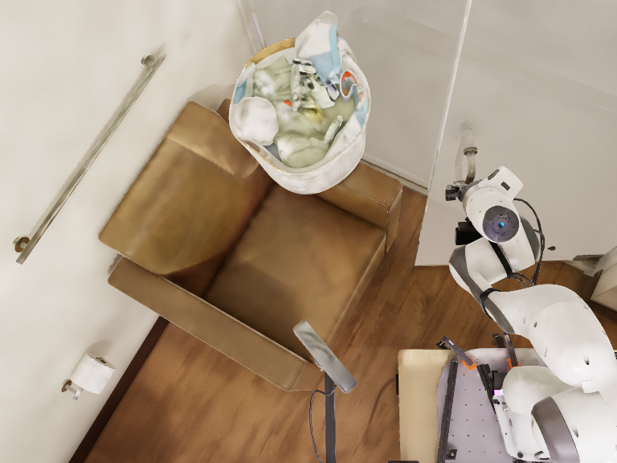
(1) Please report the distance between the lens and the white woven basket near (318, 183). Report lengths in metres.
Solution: 1.70 meters
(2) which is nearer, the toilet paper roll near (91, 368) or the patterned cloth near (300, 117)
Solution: The patterned cloth
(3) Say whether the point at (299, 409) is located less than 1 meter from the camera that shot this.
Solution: No
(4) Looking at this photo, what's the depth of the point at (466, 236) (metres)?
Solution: 1.25 meters
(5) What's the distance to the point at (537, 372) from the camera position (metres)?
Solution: 1.14 meters
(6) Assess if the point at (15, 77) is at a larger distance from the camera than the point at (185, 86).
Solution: No
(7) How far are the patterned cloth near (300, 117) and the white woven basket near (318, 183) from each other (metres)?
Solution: 0.23 meters
